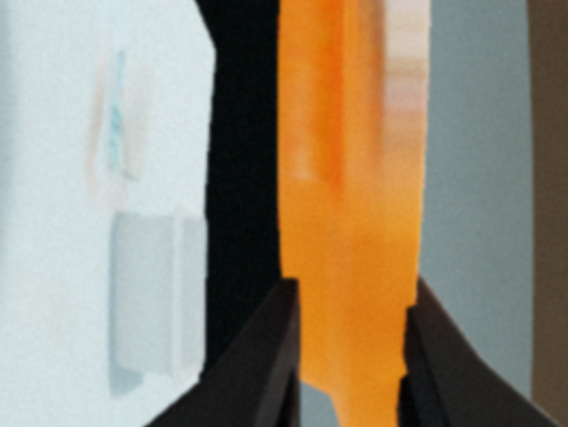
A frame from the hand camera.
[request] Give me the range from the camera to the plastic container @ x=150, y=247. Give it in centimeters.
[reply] around 40 centimeters
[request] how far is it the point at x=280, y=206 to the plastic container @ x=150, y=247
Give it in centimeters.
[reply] around 30 centimeters
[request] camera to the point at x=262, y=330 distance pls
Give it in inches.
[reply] around 4 inches
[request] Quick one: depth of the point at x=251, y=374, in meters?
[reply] around 0.08 meters
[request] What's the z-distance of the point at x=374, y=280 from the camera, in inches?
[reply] around 4 inches
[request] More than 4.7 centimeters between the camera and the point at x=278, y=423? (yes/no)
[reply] yes
